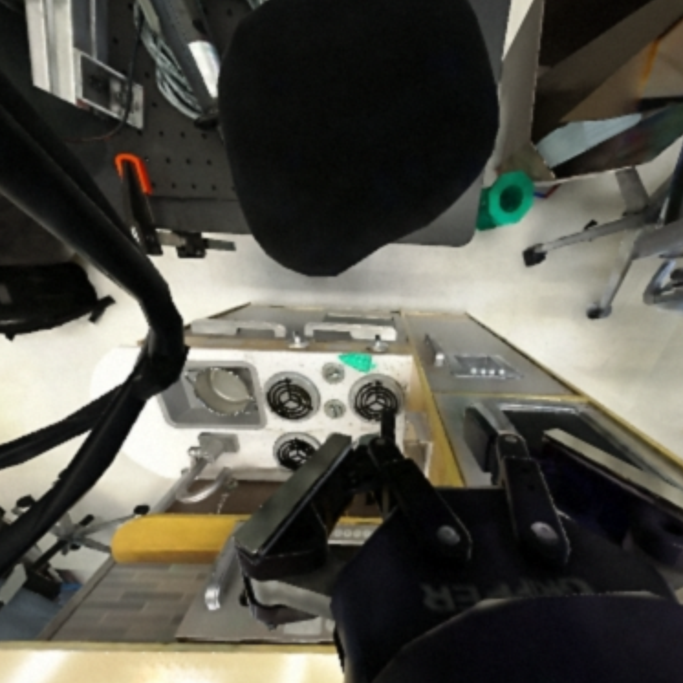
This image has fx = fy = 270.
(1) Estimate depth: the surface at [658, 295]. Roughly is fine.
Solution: 56 cm
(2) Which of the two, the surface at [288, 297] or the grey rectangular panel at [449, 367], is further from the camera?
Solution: The surface at [288, 297]
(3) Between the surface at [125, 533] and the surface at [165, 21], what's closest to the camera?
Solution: The surface at [165, 21]
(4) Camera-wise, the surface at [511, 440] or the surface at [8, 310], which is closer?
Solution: The surface at [511, 440]
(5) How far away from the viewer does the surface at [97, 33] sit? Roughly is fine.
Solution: 39 cm
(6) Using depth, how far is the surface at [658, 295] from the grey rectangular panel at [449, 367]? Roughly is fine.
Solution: 57 cm
